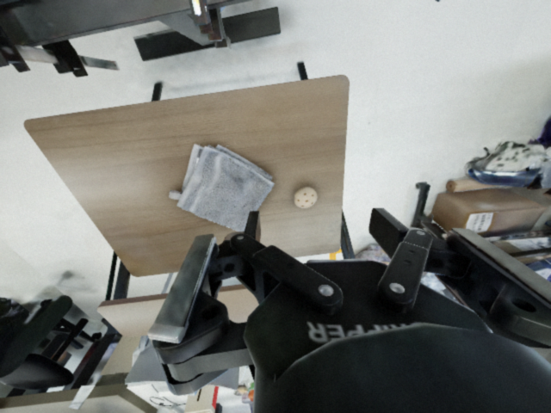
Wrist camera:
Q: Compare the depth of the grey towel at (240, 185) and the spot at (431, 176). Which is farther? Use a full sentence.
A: Between the grey towel at (240, 185) and the spot at (431, 176), the more distant from the lens is the spot at (431, 176).
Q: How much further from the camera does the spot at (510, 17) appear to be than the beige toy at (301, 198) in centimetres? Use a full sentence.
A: How much farther the spot at (510, 17) is than the beige toy at (301, 198) from the camera: 42.1 cm.
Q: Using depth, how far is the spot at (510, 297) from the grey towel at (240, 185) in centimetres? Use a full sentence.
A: The distance of the spot at (510, 297) from the grey towel at (240, 185) is about 43.0 cm.
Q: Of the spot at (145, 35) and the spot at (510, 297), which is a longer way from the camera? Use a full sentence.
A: Between the spot at (145, 35) and the spot at (510, 297), the one lying at greater depth is the spot at (145, 35).
